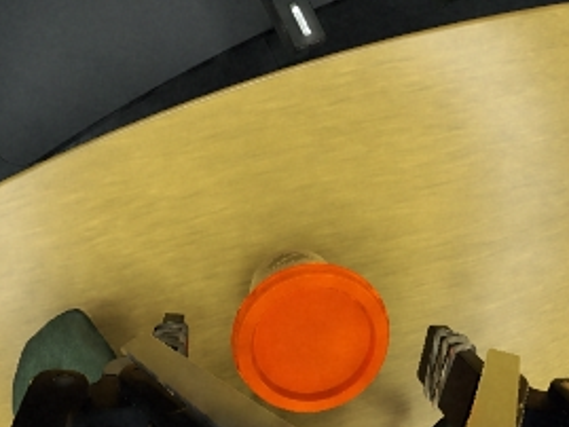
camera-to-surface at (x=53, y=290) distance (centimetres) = 18.7
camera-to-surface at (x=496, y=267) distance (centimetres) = 20.7
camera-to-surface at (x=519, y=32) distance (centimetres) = 18.9
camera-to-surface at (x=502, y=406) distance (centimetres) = 9.0
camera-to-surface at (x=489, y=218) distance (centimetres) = 20.2
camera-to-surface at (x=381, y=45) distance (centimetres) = 18.4
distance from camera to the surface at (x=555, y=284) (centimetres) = 21.3
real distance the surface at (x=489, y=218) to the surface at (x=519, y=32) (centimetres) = 8.6
